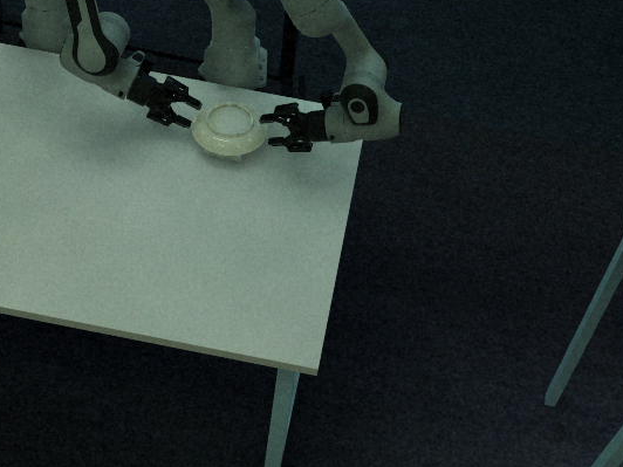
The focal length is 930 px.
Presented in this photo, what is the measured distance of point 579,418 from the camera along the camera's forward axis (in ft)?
9.088

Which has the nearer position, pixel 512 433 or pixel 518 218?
pixel 512 433

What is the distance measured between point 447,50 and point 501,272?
118.5 cm

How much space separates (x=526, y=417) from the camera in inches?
108.47

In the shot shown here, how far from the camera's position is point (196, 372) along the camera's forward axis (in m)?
2.746

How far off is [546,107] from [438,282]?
106.9 cm

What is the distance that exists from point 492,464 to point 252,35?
136.9cm

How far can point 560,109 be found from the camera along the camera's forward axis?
3704mm

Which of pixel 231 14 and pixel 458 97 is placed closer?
pixel 231 14

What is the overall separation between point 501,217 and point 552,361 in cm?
60.3

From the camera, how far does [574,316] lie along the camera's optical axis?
3021 millimetres

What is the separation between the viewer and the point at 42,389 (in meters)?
2.662

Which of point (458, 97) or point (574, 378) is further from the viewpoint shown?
point (458, 97)

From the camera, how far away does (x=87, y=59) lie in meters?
2.034

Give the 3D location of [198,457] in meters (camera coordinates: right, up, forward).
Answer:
(-0.312, -0.617, 2.572)

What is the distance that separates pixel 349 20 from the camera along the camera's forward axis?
6.636 ft

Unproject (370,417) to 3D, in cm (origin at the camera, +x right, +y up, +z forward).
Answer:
(17.2, -53.5, 270.5)

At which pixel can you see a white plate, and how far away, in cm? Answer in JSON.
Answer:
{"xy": [241, 138], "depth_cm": 220.8}
